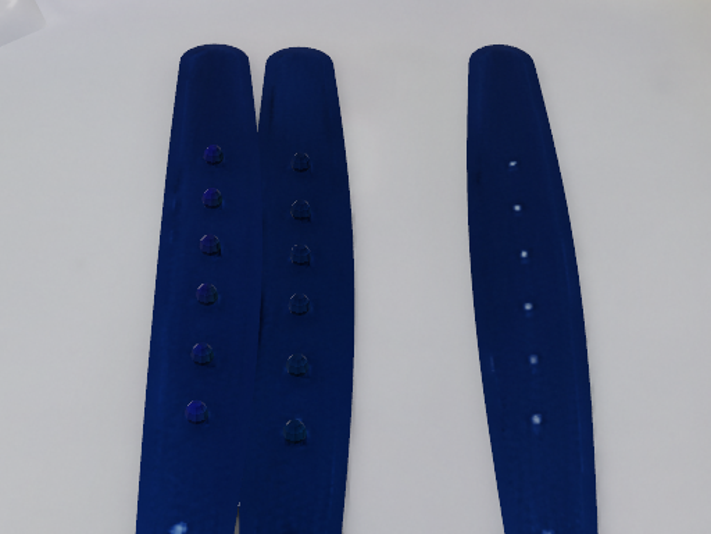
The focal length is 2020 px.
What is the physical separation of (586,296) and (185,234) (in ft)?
0.581

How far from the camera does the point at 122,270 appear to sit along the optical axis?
0.870m

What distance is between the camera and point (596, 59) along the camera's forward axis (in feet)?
3.366

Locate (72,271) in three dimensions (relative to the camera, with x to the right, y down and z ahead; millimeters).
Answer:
(-121, 2, 869)

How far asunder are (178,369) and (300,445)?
0.067 metres

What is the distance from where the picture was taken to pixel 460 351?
32.67 inches

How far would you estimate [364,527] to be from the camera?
2.440ft

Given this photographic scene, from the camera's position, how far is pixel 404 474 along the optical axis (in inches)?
30.22

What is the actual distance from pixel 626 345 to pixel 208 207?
7.84 inches

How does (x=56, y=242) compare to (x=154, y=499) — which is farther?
(x=56, y=242)

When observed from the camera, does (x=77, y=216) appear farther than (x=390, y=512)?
Yes

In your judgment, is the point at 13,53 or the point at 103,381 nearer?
the point at 103,381

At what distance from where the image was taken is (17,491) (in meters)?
0.756

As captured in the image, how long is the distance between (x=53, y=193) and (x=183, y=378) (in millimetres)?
152

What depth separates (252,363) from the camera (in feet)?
2.678

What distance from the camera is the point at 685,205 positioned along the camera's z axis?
920 millimetres

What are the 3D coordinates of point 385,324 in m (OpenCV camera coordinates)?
(0.012, 0.024, 0.843)
